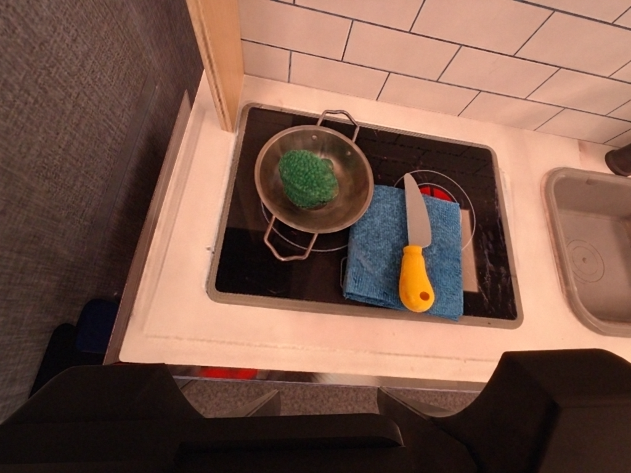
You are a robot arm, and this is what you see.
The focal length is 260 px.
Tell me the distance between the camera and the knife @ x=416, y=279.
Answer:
It's roughly 202 mm from the lens.
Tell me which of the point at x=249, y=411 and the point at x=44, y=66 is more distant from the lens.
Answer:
The point at x=44, y=66 is deeper.
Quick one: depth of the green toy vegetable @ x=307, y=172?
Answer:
The depth is 193 mm.
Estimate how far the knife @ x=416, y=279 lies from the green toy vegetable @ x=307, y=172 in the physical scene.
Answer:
I'd say 118 mm.
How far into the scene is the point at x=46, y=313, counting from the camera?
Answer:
Somewhere near 213 mm.
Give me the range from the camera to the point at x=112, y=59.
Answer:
Depth: 252 mm.
